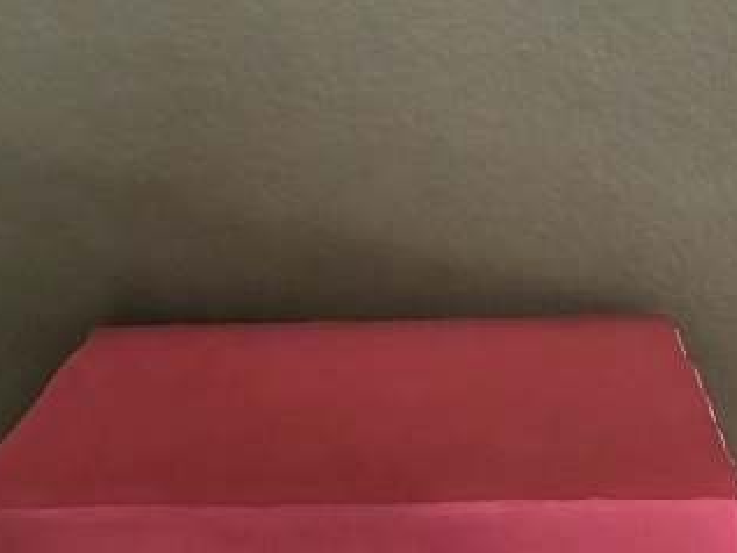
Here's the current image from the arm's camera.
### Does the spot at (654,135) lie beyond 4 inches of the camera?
yep

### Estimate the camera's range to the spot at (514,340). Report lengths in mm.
185 millimetres

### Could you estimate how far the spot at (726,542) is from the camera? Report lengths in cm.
14 centimetres

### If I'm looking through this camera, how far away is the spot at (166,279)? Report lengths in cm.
20 centimetres

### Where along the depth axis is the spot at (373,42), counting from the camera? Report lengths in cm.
19 centimetres

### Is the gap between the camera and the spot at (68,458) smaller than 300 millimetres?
yep

